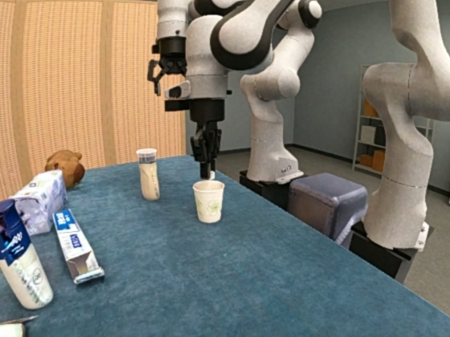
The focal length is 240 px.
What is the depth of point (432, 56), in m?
0.27
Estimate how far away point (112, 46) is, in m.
1.11
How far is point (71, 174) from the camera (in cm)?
74.7
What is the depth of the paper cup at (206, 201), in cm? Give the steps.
Physical size ≈ 5.8 cm
Endpoints: (196, 201), (221, 201)
Apparent size = 221 - 196 = 25 px
Distance = focal length · physical size / apparent size = 240 · 5.8 / 25 = 55.7 cm
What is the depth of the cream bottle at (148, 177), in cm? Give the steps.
Physical size ≈ 10.8 cm
Endpoints: (147, 163), (151, 200)
Apparent size = √((151 - 147)² + (200 - 163)²) = 37 px
Distance = focal length · physical size / apparent size = 240 · 10.8 / 37 = 70.1 cm
